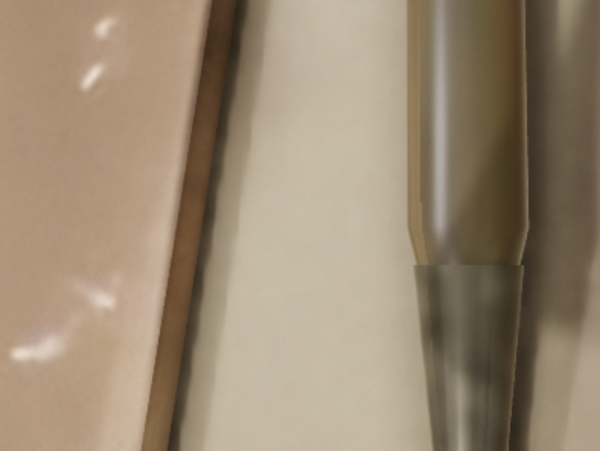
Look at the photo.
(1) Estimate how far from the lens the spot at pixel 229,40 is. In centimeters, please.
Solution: approximately 19.3 centimeters
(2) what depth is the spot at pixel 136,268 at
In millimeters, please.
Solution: approximately 182 millimeters
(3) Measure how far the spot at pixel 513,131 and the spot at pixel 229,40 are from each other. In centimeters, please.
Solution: approximately 7.5 centimeters
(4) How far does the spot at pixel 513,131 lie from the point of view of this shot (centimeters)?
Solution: approximately 14.9 centimeters
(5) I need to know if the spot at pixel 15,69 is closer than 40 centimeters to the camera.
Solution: yep
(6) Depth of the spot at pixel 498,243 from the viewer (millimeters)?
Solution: approximately 147 millimeters
